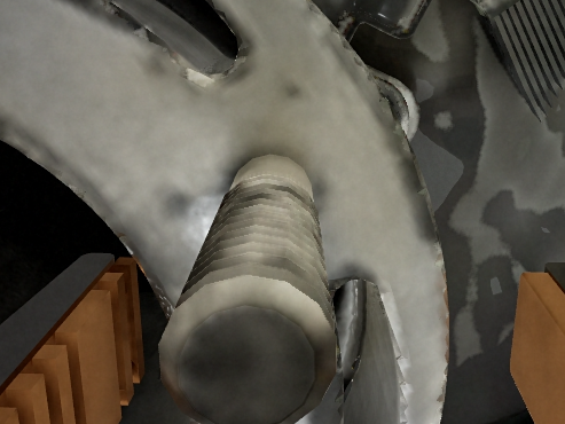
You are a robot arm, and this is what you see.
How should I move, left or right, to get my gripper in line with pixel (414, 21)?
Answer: right
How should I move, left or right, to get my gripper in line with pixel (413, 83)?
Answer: right
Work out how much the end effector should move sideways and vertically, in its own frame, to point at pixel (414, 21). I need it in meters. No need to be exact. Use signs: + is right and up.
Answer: [0.01, 0.04]
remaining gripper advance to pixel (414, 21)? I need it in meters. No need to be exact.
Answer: 0.02
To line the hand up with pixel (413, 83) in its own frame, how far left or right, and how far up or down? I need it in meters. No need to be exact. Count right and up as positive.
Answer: [0.02, 0.02]
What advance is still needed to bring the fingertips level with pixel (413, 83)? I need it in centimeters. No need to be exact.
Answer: 8
